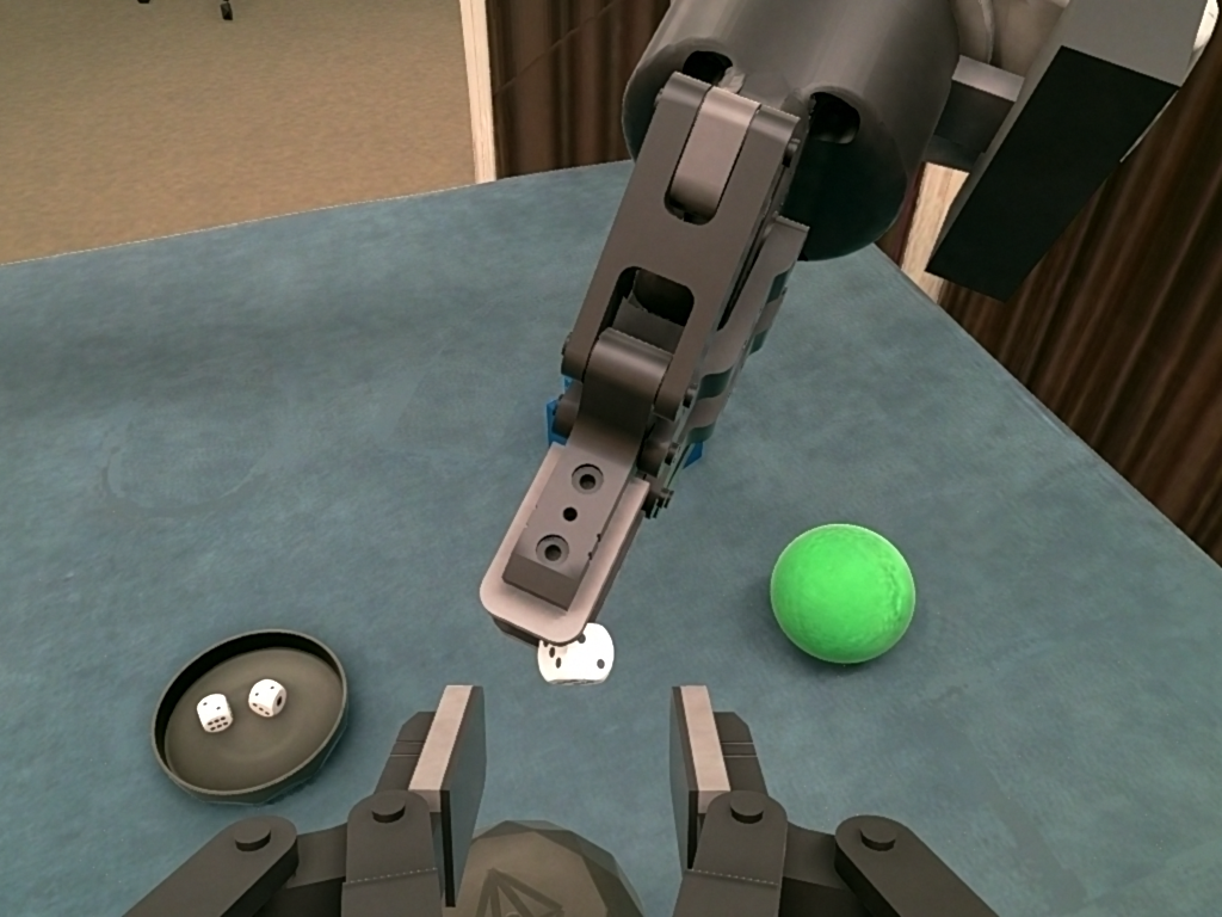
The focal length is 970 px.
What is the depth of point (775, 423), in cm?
58.4
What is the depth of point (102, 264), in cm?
71.1
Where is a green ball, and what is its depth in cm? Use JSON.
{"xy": [862, 614], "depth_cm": 42.1}
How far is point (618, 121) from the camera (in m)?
0.899
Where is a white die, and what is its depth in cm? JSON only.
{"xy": [557, 665], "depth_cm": 19.5}
